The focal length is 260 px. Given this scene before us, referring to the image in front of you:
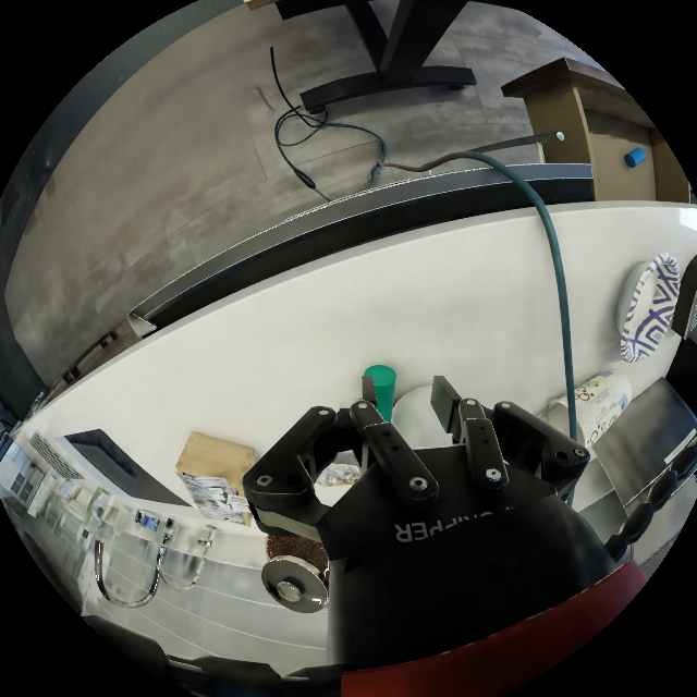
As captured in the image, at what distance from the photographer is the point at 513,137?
0.68 meters

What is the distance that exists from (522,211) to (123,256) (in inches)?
61.86

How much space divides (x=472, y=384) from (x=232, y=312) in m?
0.24

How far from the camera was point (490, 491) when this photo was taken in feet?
0.21

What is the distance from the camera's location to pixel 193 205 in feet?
2.81

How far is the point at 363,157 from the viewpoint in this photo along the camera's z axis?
31.13 inches

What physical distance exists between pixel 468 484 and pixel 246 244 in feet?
0.81

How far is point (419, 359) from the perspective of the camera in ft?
0.75

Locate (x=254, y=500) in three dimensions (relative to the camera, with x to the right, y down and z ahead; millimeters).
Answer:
(-30, 49, 71)

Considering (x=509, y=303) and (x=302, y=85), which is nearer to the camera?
(x=509, y=303)

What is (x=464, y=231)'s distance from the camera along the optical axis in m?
0.17

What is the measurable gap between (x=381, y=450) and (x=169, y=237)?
51.10 inches

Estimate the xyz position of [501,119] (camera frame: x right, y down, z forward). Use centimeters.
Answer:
(62.6, -93.8, 64.1)

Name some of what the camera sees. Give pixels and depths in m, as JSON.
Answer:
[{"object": "blue patterned bowl", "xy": [638, 331], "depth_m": 0.198}, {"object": "teal cable", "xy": [573, 432], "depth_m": 0.179}]

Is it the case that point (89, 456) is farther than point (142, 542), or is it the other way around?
point (142, 542)

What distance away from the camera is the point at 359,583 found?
37mm

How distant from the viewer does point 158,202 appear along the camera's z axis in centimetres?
82.5

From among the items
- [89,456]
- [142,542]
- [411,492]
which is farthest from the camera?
[142,542]
